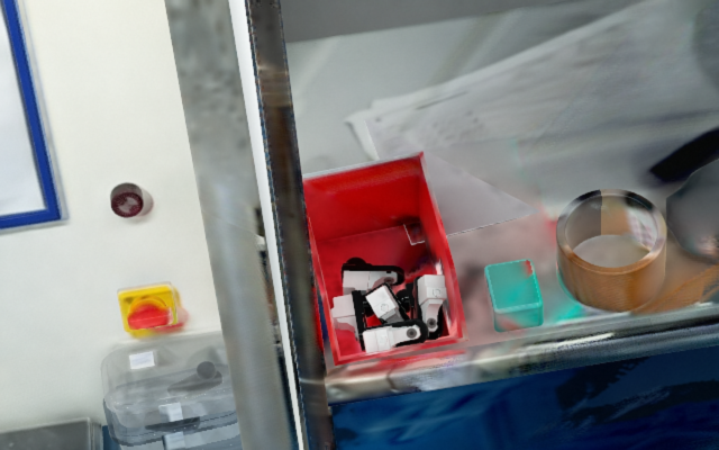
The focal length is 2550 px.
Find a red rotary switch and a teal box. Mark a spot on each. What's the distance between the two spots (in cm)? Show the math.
Red rotary switch: at (146, 312), depth ≈ 239.1 cm
Teal box: at (504, 304), depth ≈ 210.9 cm
Difference in the image plane ≈ 32.0 cm
Depth difference = 239.1 − 210.9 = 28.2 cm
Straight-line distance = √(difference in the image plane² + depth difference²) = √(32.0² + 28.2²) = 42.7 cm
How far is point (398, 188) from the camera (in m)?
2.169
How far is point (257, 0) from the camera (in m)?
1.901
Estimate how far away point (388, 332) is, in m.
2.081
